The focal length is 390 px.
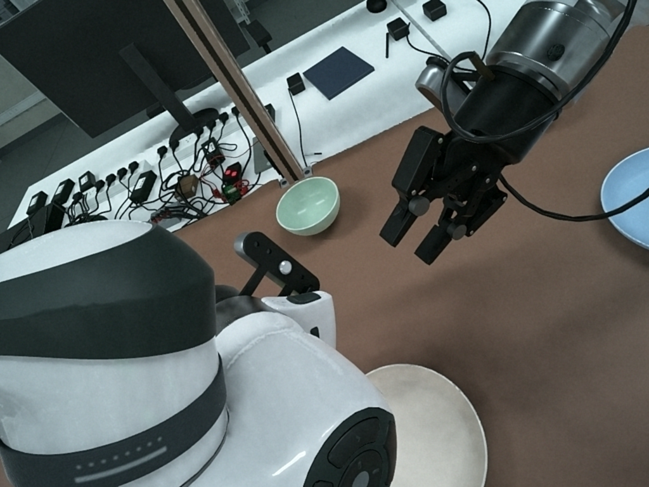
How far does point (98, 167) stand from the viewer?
146.0 cm

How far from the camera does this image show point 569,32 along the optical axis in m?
0.304

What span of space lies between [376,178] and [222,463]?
0.692m

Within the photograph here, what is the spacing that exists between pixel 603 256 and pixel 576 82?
0.326m

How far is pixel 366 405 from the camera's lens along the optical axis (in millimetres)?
188

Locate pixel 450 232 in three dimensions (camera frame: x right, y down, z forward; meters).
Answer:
(0.126, -0.011, 0.392)

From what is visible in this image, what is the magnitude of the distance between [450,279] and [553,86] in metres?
0.345

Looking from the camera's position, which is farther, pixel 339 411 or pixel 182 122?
pixel 182 122

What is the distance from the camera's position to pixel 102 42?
1078 mm

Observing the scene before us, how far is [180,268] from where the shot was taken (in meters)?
0.170

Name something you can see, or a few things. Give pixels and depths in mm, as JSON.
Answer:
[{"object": "black adapter", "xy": [429, 9], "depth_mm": 1076}, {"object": "green bowl", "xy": [321, 203], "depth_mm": 819}]

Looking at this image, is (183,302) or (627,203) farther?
(627,203)

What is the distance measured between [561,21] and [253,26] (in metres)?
1.809

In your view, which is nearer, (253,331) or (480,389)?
(253,331)

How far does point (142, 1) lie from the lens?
1.028 metres

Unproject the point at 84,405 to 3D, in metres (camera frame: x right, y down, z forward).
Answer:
(-0.090, 0.061, 0.146)

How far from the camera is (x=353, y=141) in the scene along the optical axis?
926 millimetres

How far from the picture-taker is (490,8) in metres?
1.014
